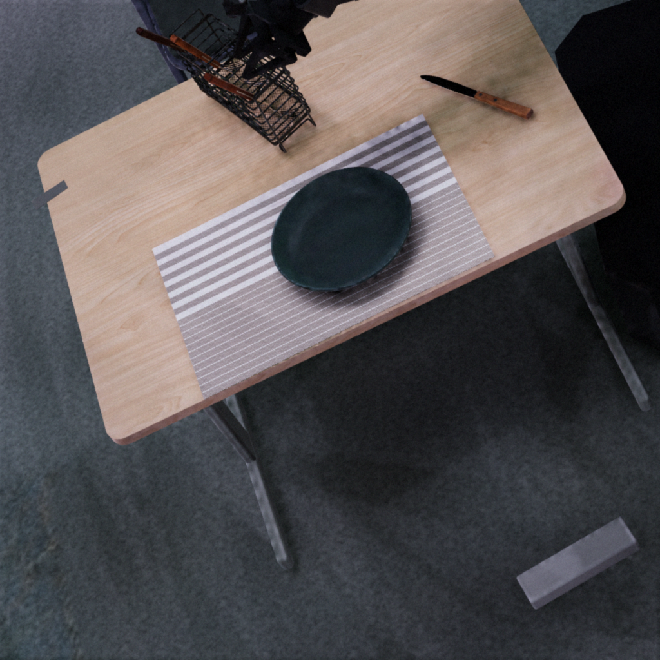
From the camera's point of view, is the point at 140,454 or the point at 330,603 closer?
the point at 330,603

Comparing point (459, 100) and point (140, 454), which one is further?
point (140, 454)

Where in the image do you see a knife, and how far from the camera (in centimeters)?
(516, 111), 245.1 centimeters

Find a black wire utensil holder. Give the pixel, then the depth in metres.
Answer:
(212, 93), 2.626 metres

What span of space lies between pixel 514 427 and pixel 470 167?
0.62 metres

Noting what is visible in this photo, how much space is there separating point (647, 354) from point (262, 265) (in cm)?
76.7

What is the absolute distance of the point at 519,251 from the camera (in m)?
2.34

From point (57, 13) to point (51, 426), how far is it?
3.664 ft

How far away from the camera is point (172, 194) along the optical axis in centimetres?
261.7

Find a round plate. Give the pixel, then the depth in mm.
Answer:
[343,249], 2430 mm

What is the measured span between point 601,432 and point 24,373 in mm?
1171

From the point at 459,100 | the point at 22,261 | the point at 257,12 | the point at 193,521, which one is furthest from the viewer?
the point at 22,261

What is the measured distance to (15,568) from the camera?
3.11m

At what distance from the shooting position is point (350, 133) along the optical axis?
255.5cm

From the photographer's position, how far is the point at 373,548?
2.87 metres

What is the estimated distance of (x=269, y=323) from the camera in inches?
95.08

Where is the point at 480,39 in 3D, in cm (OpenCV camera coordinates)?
(22.6, -43.5, 256.4)

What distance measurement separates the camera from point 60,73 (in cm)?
379.2

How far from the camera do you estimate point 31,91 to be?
12.448 ft

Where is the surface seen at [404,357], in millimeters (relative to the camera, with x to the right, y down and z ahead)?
(133, 49, 3058)
